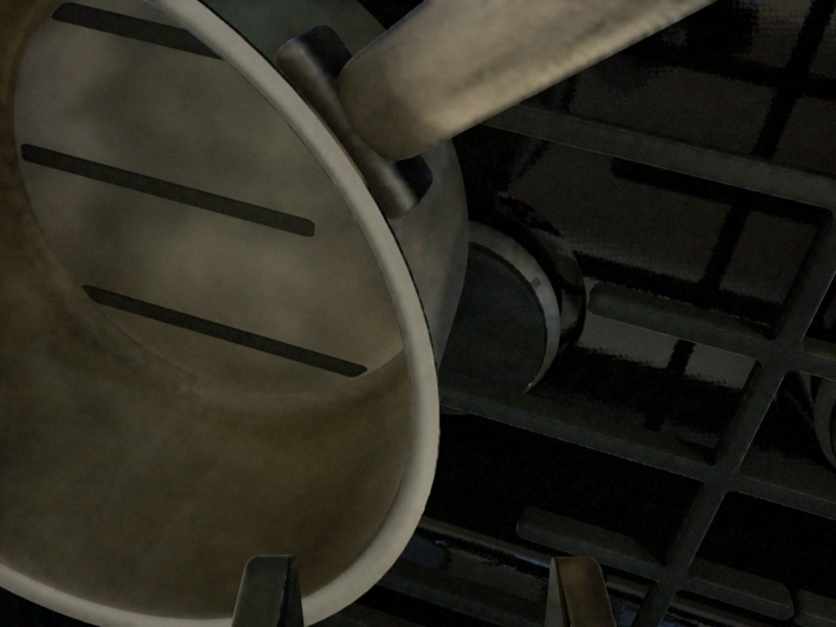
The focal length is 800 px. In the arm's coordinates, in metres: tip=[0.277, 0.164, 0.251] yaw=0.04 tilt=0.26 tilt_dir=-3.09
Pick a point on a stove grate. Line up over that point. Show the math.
Stove grate: pixel (799, 304)
Going straight down, the gripper lands at: (563, 164)
Error right in the image ≈ 0.075 m
Error up in the image ≈ -0.012 m
Image right, in the arm's axes = (cos(yaw), sin(yaw)) = (cos(0.04), sin(0.04)) = (0.999, 0.040)
Image up, in the arm's axes = (-sin(yaw), cos(yaw)) = (-0.040, 0.999)
Move = error right * image right + error up * image up = 0.075 * (0.999, 0.040) + (-0.012) * (-0.040, 0.999) = (0.075, -0.009) m
New position = tip + move = (0.277, 0.164) + (0.075, -0.009) = (0.352, 0.155) m
Distance to move = sqrt(0.075^2 + (-0.009)^2) = 0.076 m
Lined up already (within 0.02 m)? 0.076 >= 0.02, so no
